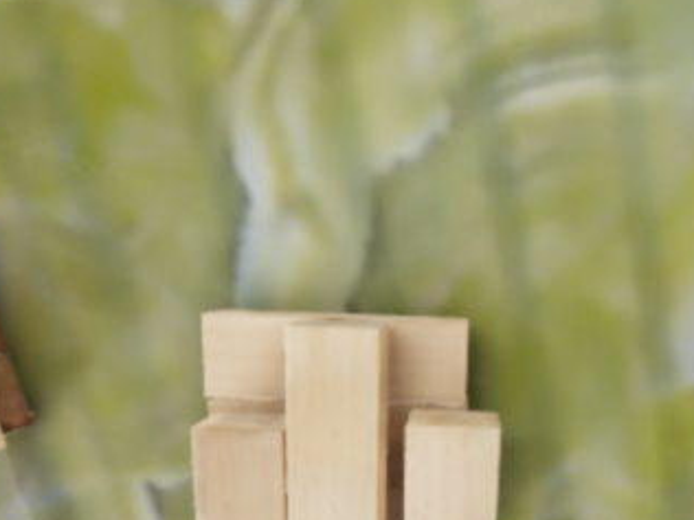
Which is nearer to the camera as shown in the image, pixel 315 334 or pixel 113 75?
pixel 315 334

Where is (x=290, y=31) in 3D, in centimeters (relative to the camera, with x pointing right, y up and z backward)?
(-1.2, 6.1, -16.7)

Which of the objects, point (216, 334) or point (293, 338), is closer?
point (293, 338)

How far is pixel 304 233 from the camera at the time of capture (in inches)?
6.48

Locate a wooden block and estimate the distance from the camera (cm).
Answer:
(444, 461), 11.9 cm

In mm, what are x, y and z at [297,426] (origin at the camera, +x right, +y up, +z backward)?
(-11, -44, -132)

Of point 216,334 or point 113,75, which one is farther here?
point 113,75

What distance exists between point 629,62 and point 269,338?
0.13m

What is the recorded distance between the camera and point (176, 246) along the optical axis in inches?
6.82

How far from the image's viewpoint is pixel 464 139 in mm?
154

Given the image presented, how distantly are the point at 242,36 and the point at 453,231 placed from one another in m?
0.08

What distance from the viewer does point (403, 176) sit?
158 mm

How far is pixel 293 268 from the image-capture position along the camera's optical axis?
0.541 ft

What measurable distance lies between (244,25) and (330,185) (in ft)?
0.16

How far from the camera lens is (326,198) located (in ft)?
0.54

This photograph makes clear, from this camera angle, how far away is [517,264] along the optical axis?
0.15 metres

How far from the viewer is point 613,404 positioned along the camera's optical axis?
0.461ft
